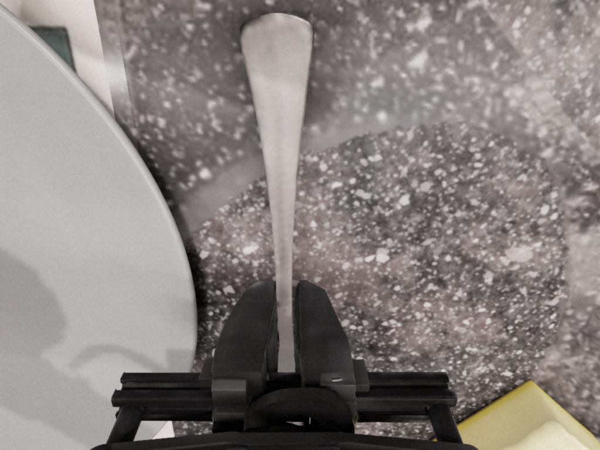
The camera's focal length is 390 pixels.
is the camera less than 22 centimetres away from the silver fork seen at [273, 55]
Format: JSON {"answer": true}
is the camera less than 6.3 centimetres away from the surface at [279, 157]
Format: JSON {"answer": false}
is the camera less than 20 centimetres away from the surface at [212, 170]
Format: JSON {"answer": true}
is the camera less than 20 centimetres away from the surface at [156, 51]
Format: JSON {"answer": true}
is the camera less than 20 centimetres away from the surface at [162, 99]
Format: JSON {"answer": true}
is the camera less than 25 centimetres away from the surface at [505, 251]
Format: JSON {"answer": true}
